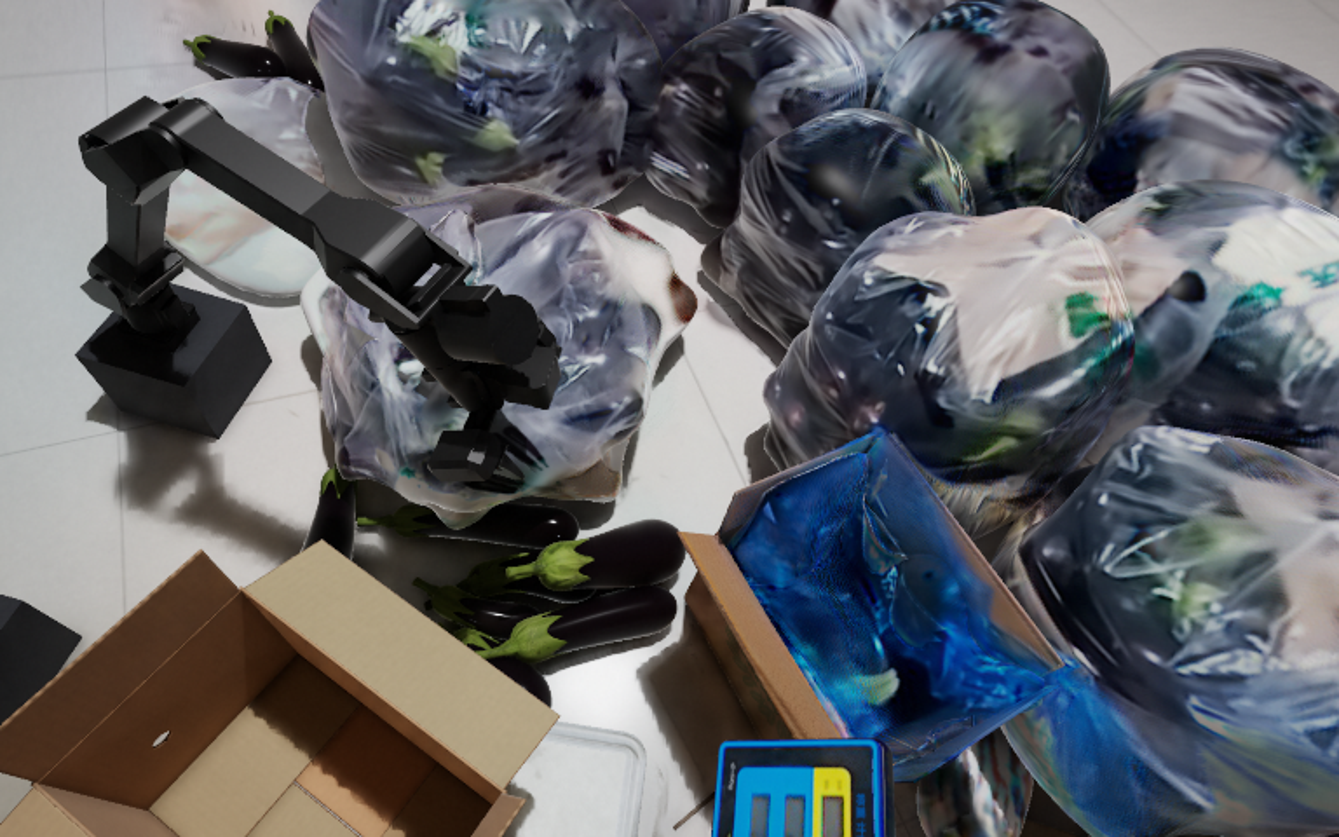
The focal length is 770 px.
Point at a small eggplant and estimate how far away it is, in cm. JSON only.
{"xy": [457, 600], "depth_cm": 92.3}
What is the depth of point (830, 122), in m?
1.112
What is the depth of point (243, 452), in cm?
103.7
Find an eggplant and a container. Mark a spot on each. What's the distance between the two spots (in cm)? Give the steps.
Eggplant: at (593, 564), depth ≈ 90.4 cm
Container: at (895, 602), depth ≈ 85.9 cm
Gap in the image plane ≈ 34.4 cm
Depth gap = 90.4 − 85.9 = 4.5 cm
Straight-line distance = √(gap in the image plane² + depth gap²) = √(34.4² + 4.5²) = 34.7 cm
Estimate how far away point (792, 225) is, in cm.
107.8
